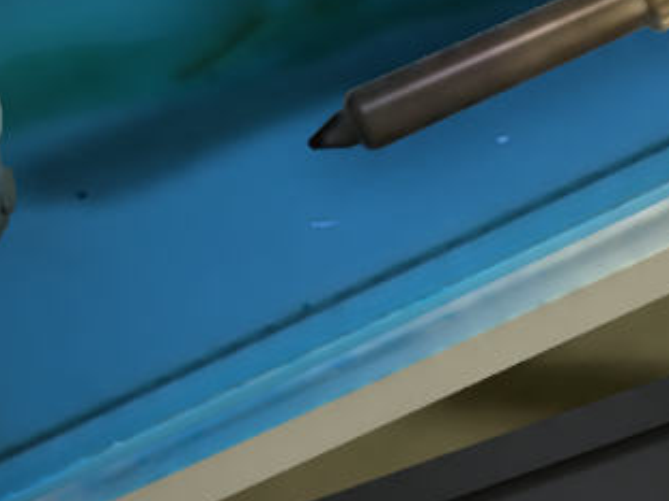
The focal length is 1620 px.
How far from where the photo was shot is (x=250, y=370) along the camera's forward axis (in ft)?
0.742

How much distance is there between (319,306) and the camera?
9.12 inches

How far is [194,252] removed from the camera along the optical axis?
0.237 metres

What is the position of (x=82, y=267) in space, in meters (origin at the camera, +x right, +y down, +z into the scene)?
(-0.036, 0.003, 0.237)

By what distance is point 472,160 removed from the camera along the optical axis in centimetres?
23.7

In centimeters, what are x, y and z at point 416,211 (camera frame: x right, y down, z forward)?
(1.2, -0.6, 23.5)

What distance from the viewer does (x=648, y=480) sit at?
1.694 feet

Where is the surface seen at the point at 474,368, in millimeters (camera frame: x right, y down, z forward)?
(21, 18, 248)

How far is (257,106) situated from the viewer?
24.4cm

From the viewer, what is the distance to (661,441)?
0.521 metres

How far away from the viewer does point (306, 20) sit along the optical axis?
248 millimetres

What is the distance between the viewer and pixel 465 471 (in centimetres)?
53.1
